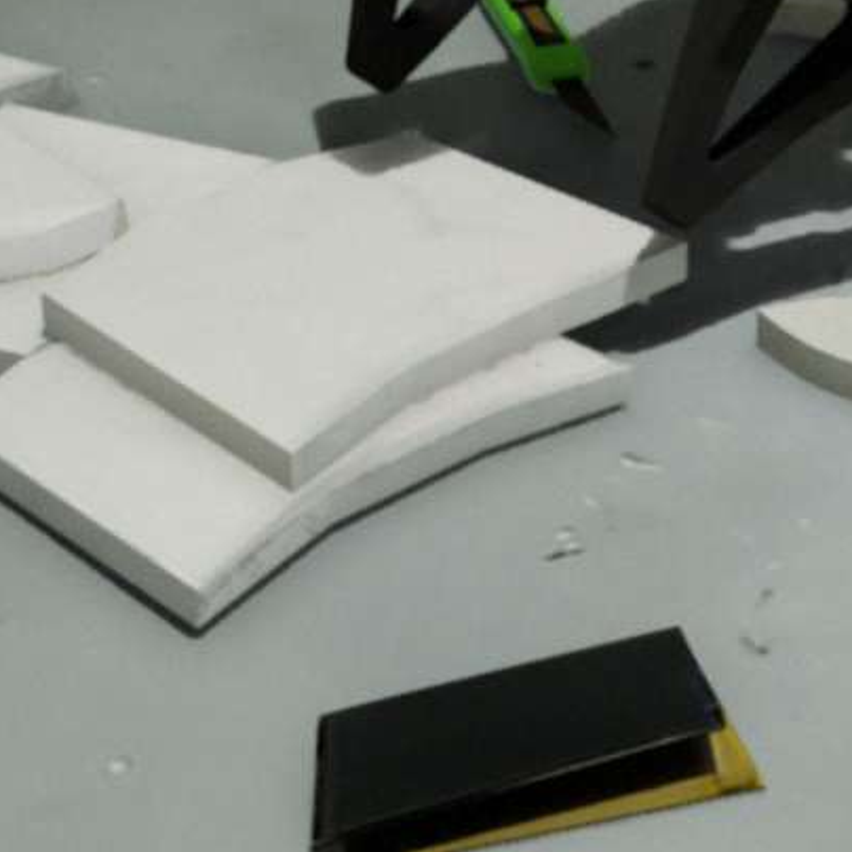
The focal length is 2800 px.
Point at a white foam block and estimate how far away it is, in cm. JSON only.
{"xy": [311, 300], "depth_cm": 58.0}
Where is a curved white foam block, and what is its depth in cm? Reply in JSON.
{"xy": [180, 490], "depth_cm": 53.4}
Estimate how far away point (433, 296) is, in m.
0.58
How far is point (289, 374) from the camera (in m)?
0.55
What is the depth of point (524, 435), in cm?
56.1
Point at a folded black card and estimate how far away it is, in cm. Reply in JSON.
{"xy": [378, 760], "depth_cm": 46.4}
